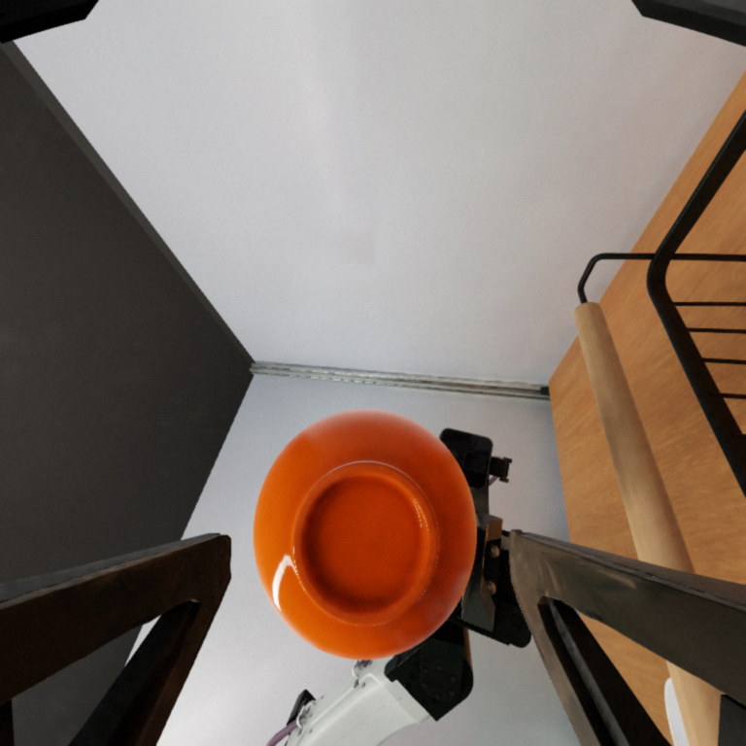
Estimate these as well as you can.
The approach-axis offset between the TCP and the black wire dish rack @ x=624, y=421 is 10.1 cm.
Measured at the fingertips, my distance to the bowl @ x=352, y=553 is 4.0 cm.
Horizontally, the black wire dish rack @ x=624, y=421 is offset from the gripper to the right.
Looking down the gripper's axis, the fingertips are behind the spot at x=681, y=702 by 3.5 cm.
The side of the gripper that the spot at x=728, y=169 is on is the right.
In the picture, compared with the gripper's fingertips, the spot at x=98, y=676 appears lower.
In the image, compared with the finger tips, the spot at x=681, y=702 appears lower.
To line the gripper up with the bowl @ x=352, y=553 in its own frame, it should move 0.7 cm left and 2.1 cm down.
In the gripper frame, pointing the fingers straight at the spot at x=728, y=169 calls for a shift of 21.2 cm right and 16.4 cm up.
